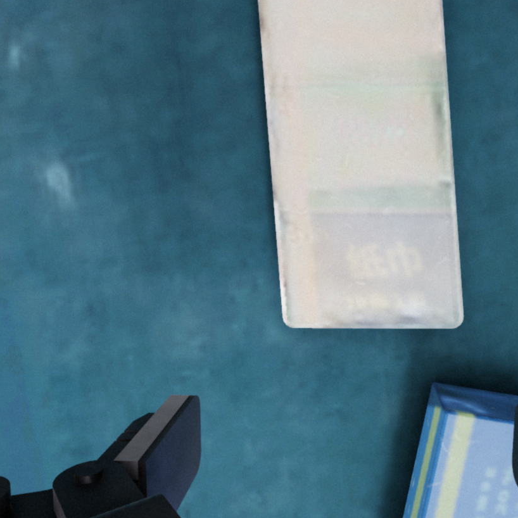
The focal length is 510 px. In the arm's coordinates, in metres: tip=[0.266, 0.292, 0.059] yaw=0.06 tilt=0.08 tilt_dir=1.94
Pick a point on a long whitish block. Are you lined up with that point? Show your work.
Long whitish block: at (325, 159)
Spot straight below the gripper: (358, 336)
Offset right in the picture ≈ -0.015 m
Offset up in the picture ≈ 0.084 m
Picture right, in the arm's axes = (cos(yaw), sin(yaw)) = (cos(0.06), sin(0.06)) = (0.998, 0.060)
Picture up, in the arm's axes = (-sin(yaw), cos(yaw)) = (-0.060, 0.998)
Move = offset right · picture right + offset up · picture up = -0.015 · (0.998, 0.060) + 0.084 · (-0.060, 0.998) = (-0.020, 0.083) m
Target = tip + move = (0.266, 0.292) + (-0.020, 0.083) = (0.246, 0.375) m
Distance to move = √((-0.020)² + 0.083²) = 0.085 m
Lined up (within 0.02 m)? 0.085 ≥ 0.02, so no
